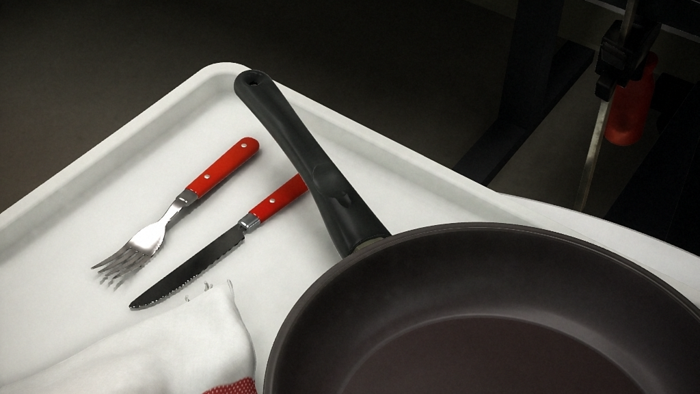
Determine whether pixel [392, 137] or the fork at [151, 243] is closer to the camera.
The fork at [151, 243] is closer to the camera.
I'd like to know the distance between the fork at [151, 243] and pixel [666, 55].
164.9 cm or so.
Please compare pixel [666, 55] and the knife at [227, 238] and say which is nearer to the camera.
Looks like the knife at [227, 238].
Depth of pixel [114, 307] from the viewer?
83.3 cm.
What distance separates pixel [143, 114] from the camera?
Maybe 95.5 cm.
